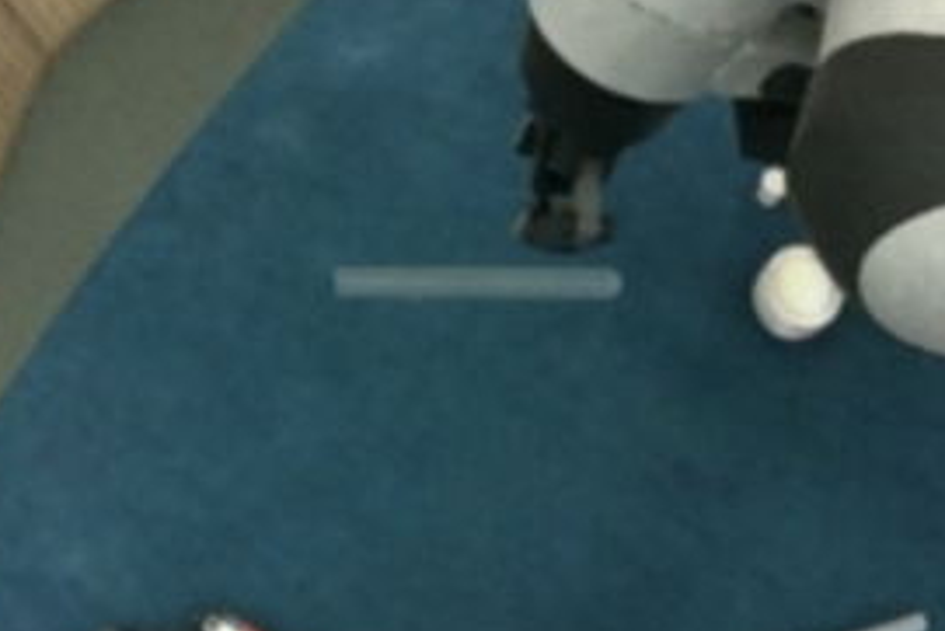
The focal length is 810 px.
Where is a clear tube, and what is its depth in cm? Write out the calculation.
Location: (353, 284)
Endpoints: (335, 284), (620, 284)
Apparent size = 620 − 335 = 285 px
True size ≈ 19.7 cm
Depth = focal length × true size ÷ apparent size = 810 × 19.7 ÷ 285 = 56.0 cm
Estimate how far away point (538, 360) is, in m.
0.553
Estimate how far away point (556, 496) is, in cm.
52.6
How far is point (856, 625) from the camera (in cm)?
46.8
